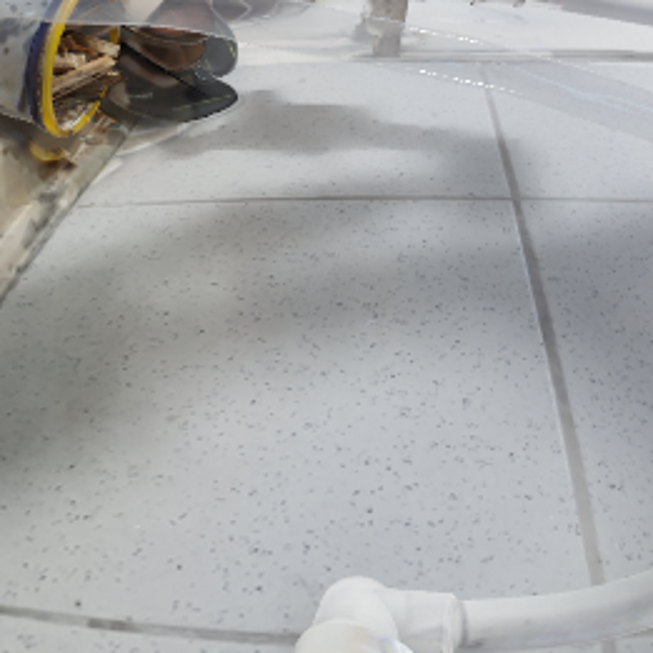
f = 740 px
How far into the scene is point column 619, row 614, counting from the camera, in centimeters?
about 19.6 cm
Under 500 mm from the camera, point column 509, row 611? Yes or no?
yes
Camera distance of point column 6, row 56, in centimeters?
about 50.4 cm
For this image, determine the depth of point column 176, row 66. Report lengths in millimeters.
about 675 mm
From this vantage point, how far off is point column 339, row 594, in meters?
about 0.213 m
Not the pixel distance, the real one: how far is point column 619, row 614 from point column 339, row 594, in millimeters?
about 85 mm
